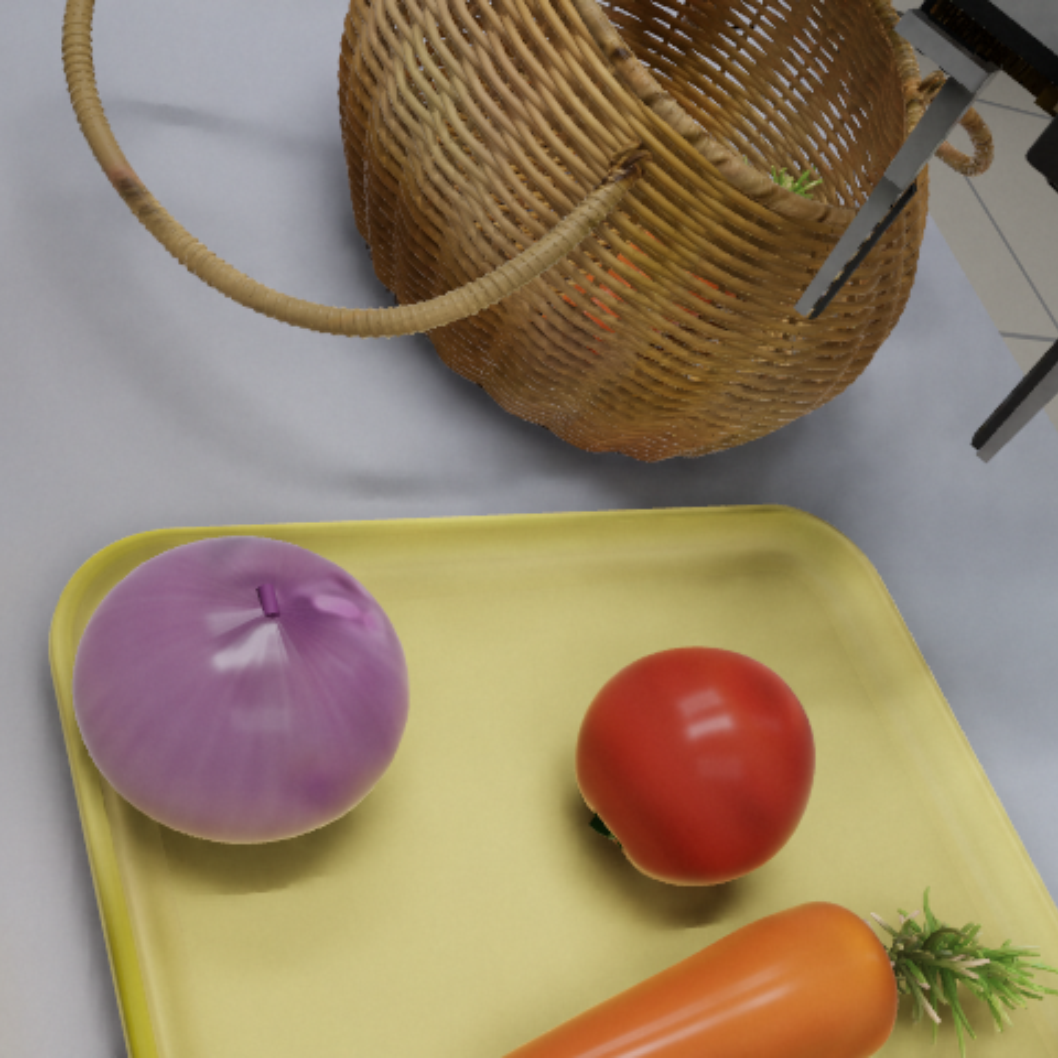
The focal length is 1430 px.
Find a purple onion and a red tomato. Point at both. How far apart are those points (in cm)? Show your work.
Purple onion: at (236, 724), depth ≈ 33.3 cm
Red tomato: at (688, 803), depth ≈ 38.8 cm
Gap in the image plane ≈ 10.9 cm
Depth gap = 38.8 − 33.3 = 5.5 cm
Total distance = √(gap in the image plane² + depth gap²) = √(10.9² + 5.5²) = 12.2 cm
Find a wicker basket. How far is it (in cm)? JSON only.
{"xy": [516, 144], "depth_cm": 44.0}
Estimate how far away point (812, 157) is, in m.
0.63
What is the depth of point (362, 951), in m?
0.38
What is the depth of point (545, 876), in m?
0.41
